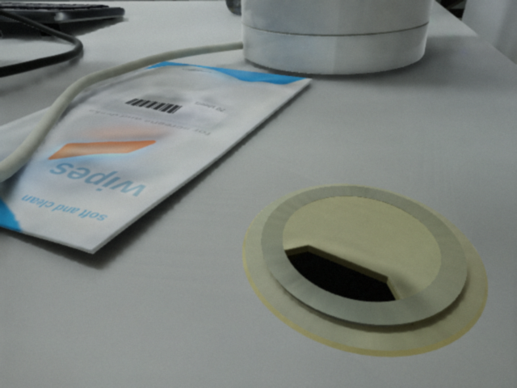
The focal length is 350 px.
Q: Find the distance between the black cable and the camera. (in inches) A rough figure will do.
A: 12 in
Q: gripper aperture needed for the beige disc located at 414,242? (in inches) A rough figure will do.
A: 3 in
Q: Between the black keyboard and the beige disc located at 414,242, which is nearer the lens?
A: the beige disc
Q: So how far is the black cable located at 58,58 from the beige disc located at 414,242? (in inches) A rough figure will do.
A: 12 in
